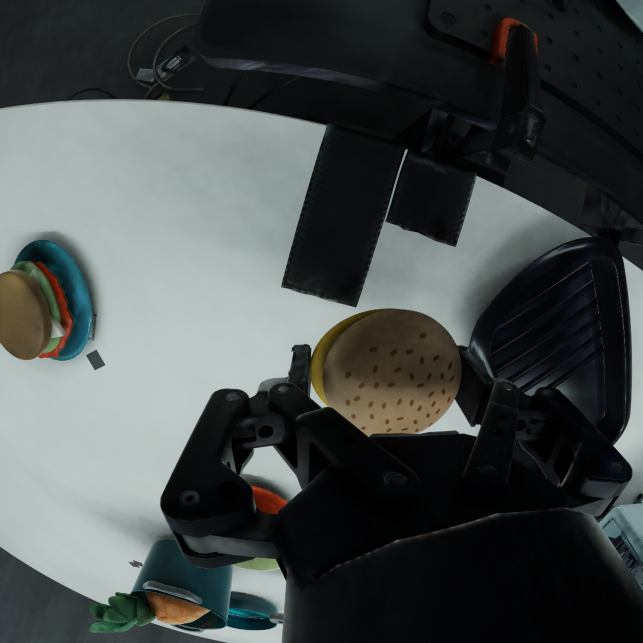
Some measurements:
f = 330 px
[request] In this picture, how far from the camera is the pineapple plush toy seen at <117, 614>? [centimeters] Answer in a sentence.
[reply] The estimated depth of the pineapple plush toy seen at <117, 614> from the camera is 21cm.
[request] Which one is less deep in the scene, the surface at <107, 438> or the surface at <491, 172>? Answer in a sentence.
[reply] Between the surface at <107, 438> and the surface at <491, 172>, the one closer to the camera is the surface at <107, 438>.
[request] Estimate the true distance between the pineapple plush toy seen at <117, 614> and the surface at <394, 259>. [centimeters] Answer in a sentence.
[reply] From the pineapple plush toy seen at <117, 614> to the surface at <394, 259> it is 44cm.
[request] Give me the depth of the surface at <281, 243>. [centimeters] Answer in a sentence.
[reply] The range from the camera to the surface at <281, 243> is 20cm.
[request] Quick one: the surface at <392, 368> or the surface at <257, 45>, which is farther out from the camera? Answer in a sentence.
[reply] Between the surface at <257, 45> and the surface at <392, 368>, the greater distance from the camera belongs to the surface at <257, 45>.
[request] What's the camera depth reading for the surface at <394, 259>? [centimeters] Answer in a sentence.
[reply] The scene depth at the surface at <394, 259> is 21cm.
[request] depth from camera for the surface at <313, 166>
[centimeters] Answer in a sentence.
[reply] The range from the camera to the surface at <313, 166> is 19cm.
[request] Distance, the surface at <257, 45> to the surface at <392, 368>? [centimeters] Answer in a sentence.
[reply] The straight-line distance between the surface at <257, 45> and the surface at <392, 368> is 20cm.
